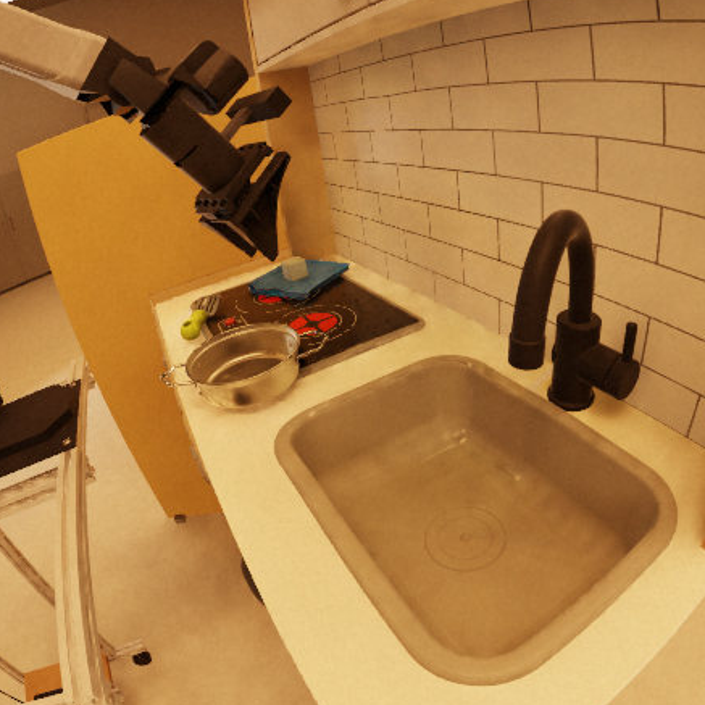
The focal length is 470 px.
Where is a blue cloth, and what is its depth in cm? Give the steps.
Position in the image: (334, 270)
Endpoints: (250, 290), (345, 271)
Span in the image = sqrt((345 - 250)^2 + (290 - 271)^2) = 97 px
True span: about 12.5 cm
Depth = focal length * true span / span in the image = 470 * 12.5 / 97 = 60.6 cm
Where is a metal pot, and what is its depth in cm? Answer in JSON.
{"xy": [249, 371], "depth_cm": 40.9}
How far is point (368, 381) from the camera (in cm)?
38.2
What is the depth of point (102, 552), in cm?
104.1
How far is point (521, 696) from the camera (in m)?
0.153
